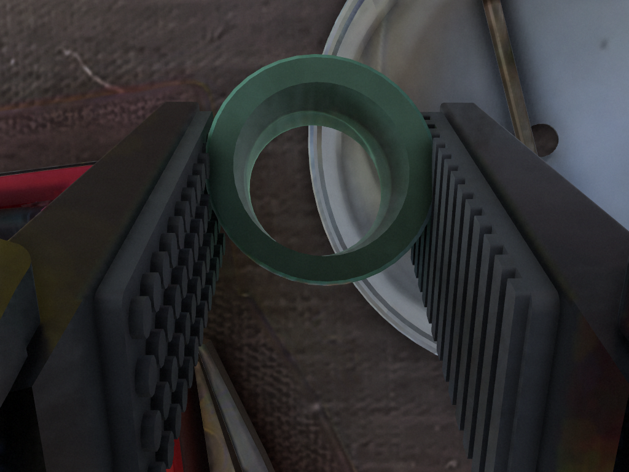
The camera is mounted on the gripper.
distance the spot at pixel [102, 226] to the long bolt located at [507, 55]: 12 cm
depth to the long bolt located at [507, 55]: 16 cm
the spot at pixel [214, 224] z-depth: 10 cm
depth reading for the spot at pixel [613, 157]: 16 cm
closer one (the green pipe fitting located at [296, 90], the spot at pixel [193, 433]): the green pipe fitting located at [296, 90]
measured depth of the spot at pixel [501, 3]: 16 cm
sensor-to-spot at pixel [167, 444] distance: 6 cm
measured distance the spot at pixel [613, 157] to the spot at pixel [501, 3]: 4 cm
